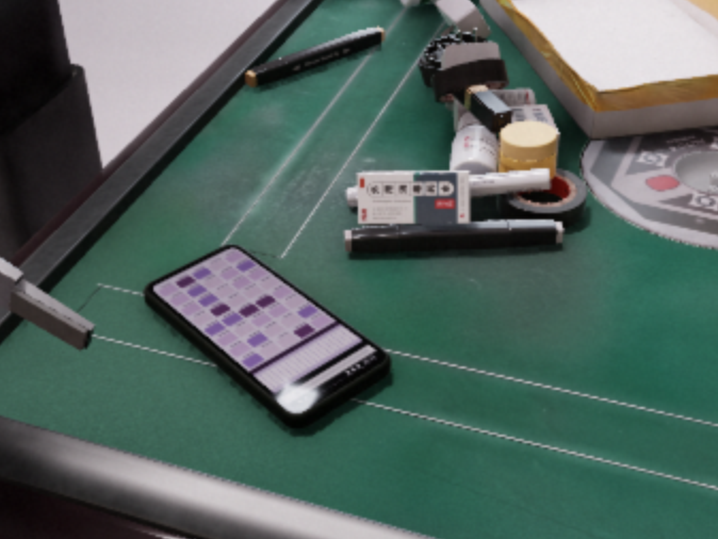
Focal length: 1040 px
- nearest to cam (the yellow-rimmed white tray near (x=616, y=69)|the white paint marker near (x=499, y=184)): white paint marker
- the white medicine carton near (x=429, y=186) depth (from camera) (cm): 70.6
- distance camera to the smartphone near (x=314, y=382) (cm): 59.8
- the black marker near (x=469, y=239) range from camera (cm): 71.0
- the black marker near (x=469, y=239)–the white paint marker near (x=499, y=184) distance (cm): 5.2
